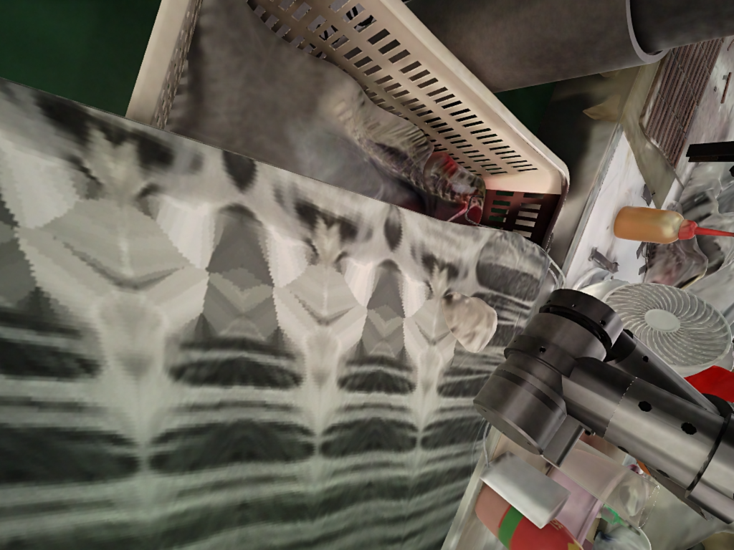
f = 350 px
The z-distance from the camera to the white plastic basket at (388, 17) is 38cm.
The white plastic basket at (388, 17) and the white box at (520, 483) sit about 72cm from each other.
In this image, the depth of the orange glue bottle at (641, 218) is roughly 65cm.
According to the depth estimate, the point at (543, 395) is 25cm from the camera.
